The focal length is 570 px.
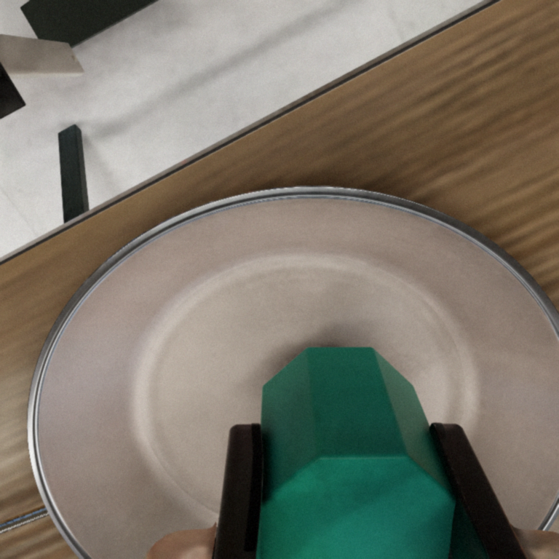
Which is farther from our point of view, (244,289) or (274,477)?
(244,289)

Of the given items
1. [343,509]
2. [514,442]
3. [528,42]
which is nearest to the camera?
[343,509]

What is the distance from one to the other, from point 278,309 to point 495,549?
0.079 meters

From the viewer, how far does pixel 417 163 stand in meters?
0.139

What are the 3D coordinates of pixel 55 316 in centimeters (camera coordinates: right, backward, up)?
(-6.0, -15.3, -1.0)

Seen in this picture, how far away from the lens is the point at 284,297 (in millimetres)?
150

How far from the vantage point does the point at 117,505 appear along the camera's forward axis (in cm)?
15.9

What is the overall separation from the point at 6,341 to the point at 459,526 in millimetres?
123

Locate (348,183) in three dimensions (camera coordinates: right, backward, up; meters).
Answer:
(0.017, -0.140, 0.024)

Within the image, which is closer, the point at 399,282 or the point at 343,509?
the point at 343,509

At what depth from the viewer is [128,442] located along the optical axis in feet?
0.528

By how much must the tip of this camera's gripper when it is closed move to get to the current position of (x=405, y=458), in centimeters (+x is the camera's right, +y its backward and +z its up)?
(0.7, 2.7, 0.7)

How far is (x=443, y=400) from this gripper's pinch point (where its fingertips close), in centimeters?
4.9

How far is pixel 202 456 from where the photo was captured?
6.62 inches

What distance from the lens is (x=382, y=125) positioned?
0.444ft

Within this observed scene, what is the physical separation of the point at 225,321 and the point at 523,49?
0.098 m

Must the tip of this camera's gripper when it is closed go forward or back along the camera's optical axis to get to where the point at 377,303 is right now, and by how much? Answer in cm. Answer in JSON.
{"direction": "forward", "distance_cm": 2.6}

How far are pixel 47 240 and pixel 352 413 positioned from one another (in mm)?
89

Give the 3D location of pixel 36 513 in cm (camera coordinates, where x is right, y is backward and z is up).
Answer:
(-6.4, -14.8, -6.1)

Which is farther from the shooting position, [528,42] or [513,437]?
[513,437]

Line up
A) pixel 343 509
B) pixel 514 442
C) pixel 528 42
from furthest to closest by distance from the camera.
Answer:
1. pixel 514 442
2. pixel 528 42
3. pixel 343 509

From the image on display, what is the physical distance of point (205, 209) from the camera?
0.117 metres

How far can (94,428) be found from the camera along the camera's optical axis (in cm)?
15.1

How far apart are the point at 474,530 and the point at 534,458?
6.7 cm

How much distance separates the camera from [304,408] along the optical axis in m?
0.114

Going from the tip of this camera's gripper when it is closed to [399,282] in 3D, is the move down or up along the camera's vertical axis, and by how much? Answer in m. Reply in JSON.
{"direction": "up", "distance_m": 0.038}
